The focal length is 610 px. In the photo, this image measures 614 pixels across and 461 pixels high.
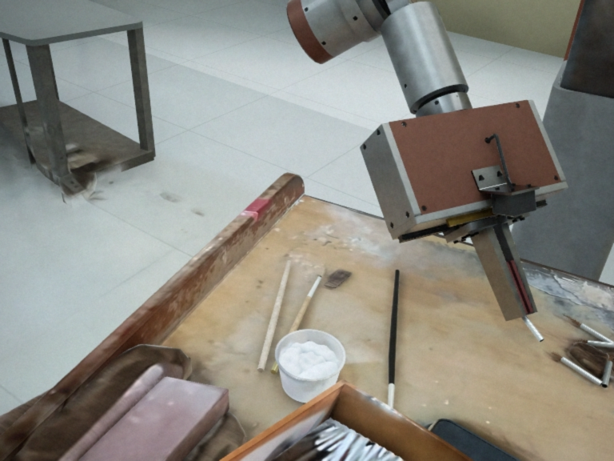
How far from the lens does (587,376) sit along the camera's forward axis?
1.541 feet

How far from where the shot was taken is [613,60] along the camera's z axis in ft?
2.552

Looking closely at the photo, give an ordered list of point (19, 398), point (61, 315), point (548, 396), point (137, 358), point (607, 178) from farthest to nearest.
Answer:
point (61, 315)
point (19, 398)
point (607, 178)
point (548, 396)
point (137, 358)

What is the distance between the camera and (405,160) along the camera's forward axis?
46.5cm

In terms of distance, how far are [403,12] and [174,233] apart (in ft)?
5.286

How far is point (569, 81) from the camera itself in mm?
814

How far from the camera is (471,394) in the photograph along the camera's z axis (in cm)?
45.4

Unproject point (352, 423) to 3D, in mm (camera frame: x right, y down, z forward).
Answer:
(28, 119, 379)

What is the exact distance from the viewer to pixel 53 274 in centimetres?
181.9

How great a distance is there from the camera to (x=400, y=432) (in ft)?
1.199

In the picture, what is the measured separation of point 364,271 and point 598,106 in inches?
17.71

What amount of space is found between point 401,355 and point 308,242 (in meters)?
0.165

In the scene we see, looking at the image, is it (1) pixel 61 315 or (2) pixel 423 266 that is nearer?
(2) pixel 423 266

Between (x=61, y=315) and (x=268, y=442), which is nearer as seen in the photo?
(x=268, y=442)

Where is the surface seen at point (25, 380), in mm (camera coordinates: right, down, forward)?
(-679, 362, 1484)

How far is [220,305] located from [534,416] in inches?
10.23

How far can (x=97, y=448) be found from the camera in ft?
1.213
